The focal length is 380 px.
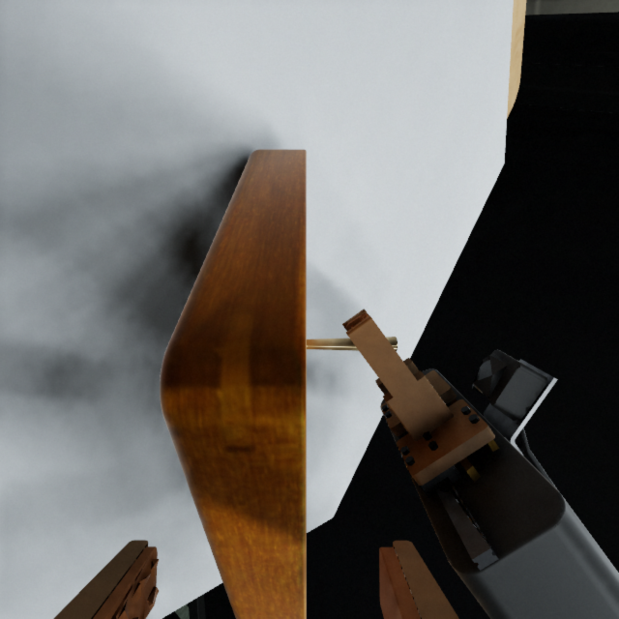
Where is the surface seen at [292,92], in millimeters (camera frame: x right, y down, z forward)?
(-7, -86, 151)

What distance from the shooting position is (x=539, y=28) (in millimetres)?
1159

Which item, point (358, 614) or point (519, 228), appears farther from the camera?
point (519, 228)

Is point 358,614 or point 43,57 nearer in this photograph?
point 43,57

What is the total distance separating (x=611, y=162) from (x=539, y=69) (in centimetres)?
36.7

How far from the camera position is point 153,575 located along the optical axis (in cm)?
8.0

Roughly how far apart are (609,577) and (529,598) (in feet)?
0.091

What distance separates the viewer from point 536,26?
1.159m

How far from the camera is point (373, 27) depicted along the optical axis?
0.176 meters

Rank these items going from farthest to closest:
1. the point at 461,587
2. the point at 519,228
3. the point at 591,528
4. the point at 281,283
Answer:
the point at 519,228 > the point at 461,587 > the point at 591,528 > the point at 281,283

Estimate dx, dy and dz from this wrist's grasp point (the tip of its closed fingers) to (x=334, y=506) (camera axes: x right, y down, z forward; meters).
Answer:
(0.038, 0.175, 0.365)

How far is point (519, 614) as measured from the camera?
0.125 m

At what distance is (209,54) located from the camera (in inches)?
4.61

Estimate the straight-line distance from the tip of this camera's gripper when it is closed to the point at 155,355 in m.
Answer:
0.089

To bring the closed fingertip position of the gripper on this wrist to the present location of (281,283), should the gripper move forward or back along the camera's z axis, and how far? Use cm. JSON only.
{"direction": "back", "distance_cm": 1.7}

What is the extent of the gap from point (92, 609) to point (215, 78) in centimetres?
13.7

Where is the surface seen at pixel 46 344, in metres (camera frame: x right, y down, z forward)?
(-0.076, 0.010, 0.110)

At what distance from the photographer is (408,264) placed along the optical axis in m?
0.340

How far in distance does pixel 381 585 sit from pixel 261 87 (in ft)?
0.505

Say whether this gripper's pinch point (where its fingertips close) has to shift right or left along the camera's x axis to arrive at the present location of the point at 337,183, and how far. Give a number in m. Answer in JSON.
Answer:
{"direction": "right", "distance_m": 0.023}

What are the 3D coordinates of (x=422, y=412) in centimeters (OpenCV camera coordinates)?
(5.1, 4.7, 17.2)

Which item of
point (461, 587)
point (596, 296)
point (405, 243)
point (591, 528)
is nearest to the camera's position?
point (405, 243)

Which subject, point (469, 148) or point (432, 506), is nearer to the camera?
point (432, 506)

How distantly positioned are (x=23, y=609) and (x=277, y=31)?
22.9 centimetres

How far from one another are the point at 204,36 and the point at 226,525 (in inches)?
5.15

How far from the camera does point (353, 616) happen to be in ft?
3.578

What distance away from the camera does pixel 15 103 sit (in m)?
0.085
